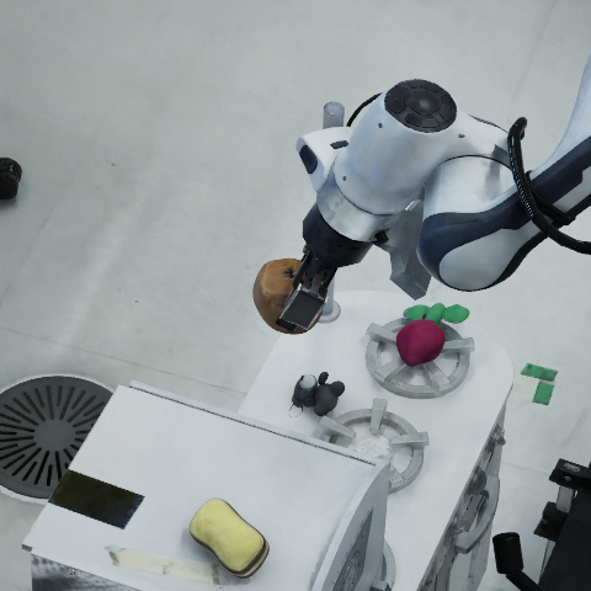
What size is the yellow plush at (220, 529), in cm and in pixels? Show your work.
Real size ≈ 8.8 cm
Edge pixels: (198, 508), (260, 567)
Apparent size = √((260 − 198)² + (567 − 508)²) = 86 px
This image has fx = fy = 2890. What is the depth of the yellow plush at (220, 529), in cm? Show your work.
Distance = focal length × real size ÷ apparent size = 2890 × 8.8 ÷ 86 = 295.7 cm
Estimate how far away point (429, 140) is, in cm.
281.5
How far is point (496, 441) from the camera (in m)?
3.64
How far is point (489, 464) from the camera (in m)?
3.68
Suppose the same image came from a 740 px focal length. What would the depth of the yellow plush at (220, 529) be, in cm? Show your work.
Distance = focal length × real size ÷ apparent size = 740 × 8.8 ÷ 86 = 75.7 cm
